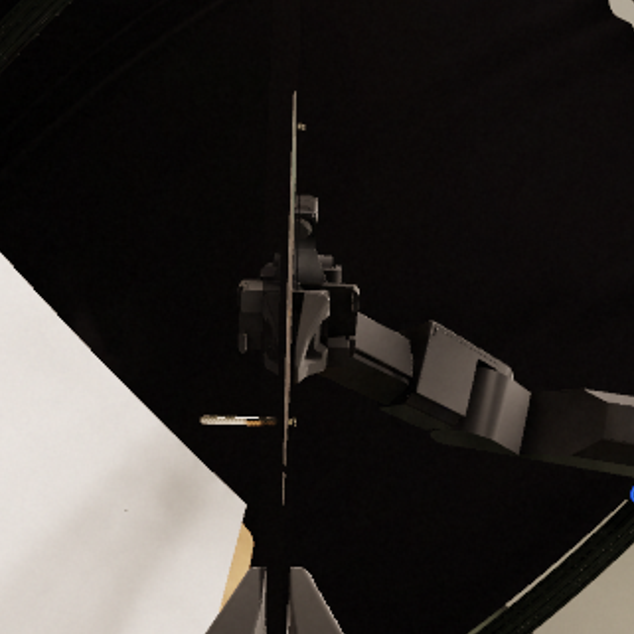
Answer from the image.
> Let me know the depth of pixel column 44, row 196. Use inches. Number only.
55.5
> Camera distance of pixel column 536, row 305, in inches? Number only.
55.3
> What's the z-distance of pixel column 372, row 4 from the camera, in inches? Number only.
51.9
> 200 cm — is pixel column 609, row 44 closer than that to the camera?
Yes
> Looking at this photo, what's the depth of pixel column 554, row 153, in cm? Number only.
134.6
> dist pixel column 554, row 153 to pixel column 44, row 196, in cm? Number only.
139.5
